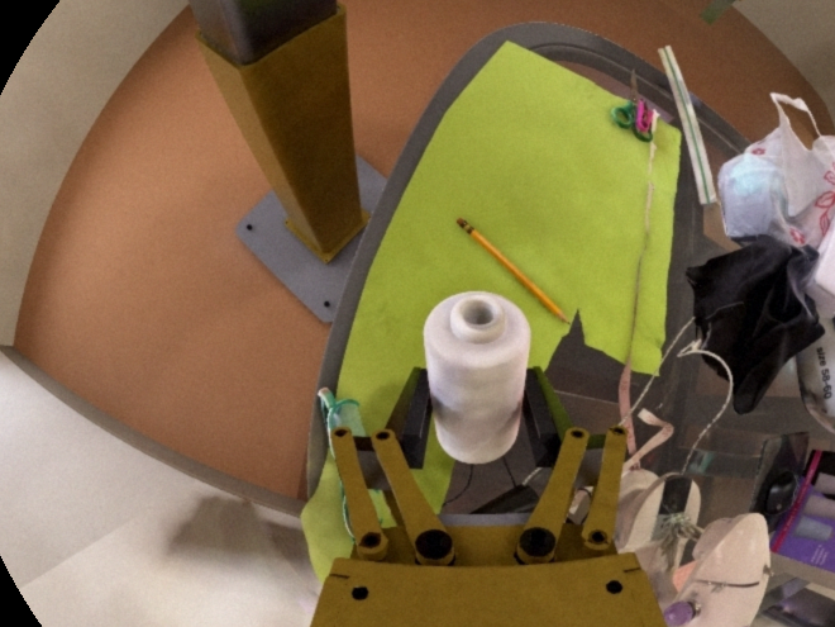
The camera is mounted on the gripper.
Operator question: is the lime green fabric @ x=581, y=219 on the right of the gripper? Write 1 for yes and 0 for no. Answer: 1
Is the black cloth @ x=763, y=321 within a radius of 6in around the gripper fingertips? Write 1 for yes and 0 for no. Answer: 0
Tell me the gap between the fingertips and the measuring tape @ x=647, y=418. Answer in inches. Answer: 9.0
